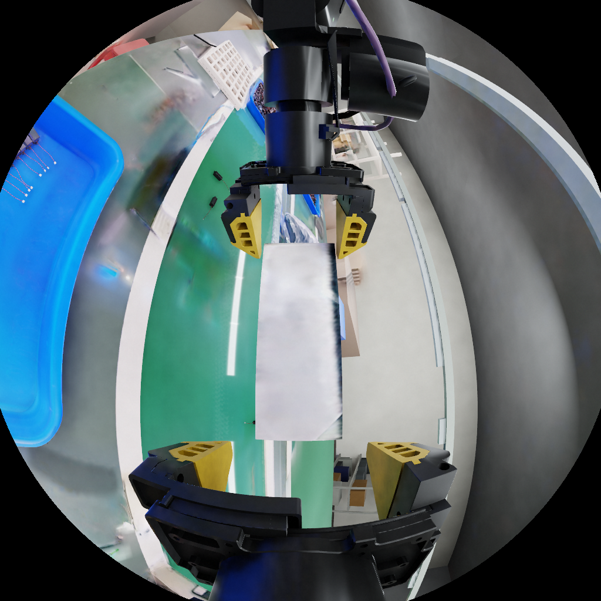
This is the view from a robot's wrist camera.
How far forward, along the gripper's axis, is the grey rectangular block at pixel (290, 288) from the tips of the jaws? 8.0 centimetres.
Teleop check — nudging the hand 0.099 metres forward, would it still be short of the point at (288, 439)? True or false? False.
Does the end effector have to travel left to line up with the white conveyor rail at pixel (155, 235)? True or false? True.
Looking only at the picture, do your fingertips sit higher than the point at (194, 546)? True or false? True.
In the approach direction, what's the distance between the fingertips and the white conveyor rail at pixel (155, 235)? 13.8 centimetres.
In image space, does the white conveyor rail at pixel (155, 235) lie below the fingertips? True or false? False.
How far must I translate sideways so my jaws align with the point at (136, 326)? Left 22.4 centimetres.
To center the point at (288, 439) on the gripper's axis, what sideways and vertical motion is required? Left 1.0 centimetres; down 1.2 centimetres.
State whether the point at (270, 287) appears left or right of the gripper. Left.
